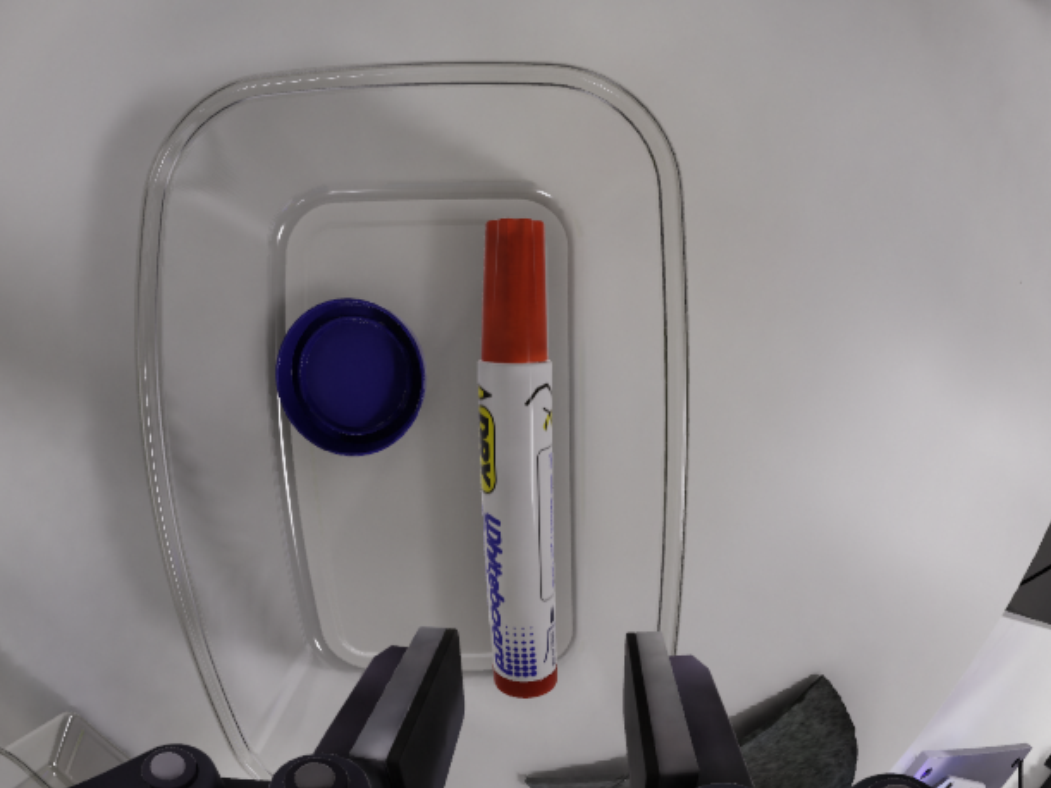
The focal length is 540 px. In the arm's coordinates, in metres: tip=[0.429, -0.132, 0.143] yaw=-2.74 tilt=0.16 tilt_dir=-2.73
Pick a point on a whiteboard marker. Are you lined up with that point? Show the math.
Whiteboard marker: at (518, 456)
Going straight down, the gripper lands at: (526, 565)
Gap right in the image ~ -0.001 m
Gap up in the image ~ 0.030 m
Image right, in the arm's axes = (cos(yaw), sin(yaw)) = (cos(-2.74), sin(-2.74)) = (-0.920, -0.391)
Image up, in the arm's axes = (-sin(yaw), cos(yaw)) = (0.391, -0.920)
Move = gap right * image right + gap up * image up = -0.001 * (-0.920, -0.391) + 0.030 * (0.391, -0.920) = (0.013, -0.027) m
New position = tip + move = (0.429, -0.132) + (0.013, -0.027) = (0.442, -0.159) m
Distance to move = sqrt(0.013**2 + (-0.027)**2) = 0.030 m
Lined up (within 0.02 m)? 0.030 >= 0.02, so no
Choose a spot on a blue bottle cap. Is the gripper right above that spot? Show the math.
Blue bottle cap: at (327, 375)
Going straight down, the gripper lands at: (526, 565)
Gap right in the image ~ -0.054 m
Gap up in the image ~ 0.048 m
Image right, in the arm's axes = (cos(yaw), sin(yaw)) = (cos(-2.74), sin(-2.74)) = (-0.920, -0.391)
Image up, in the arm's axes = (-sin(yaw), cos(yaw)) = (0.391, -0.920)
Move = gap right * image right + gap up * image up = -0.054 * (-0.920, -0.391) + 0.048 * (0.391, -0.920) = (0.068, -0.023) m
New position = tip + move = (0.429, -0.132) + (0.068, -0.023) = (0.497, -0.155) m
Distance to move = sqrt(0.068**2 + (-0.023)**2) = 0.072 m
Lined up (within 0.02 m)? 0.072 >= 0.02, so no
